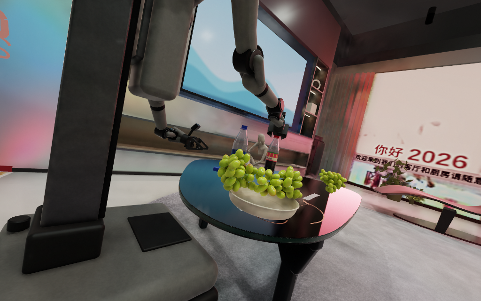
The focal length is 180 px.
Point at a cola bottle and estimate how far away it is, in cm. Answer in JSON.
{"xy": [271, 162], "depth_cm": 102.3}
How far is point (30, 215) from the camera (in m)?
0.55
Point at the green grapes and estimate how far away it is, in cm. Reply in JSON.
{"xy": [231, 167], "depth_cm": 44.5}
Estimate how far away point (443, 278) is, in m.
1.07
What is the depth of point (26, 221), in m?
0.48
